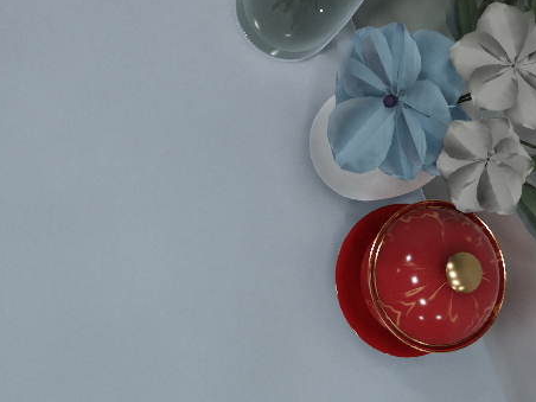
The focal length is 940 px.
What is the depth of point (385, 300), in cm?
65.5
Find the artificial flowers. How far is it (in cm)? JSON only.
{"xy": [477, 160], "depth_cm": 50.8}
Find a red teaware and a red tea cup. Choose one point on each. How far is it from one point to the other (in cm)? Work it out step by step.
Red teaware: at (448, 272), depth ≈ 63.4 cm
Red tea cup: at (369, 254), depth ≈ 68.6 cm
Offset across the image ≈ 5.0 cm
Depth offset = 68.6 − 63.4 = 5.2 cm
Straight-line distance = √(offset across the image² + depth offset²) = √(5.0² + 5.2²) = 7.2 cm
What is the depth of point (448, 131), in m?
0.50
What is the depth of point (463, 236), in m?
0.66
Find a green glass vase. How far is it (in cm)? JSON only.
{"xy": [284, 2], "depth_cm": 65.0}
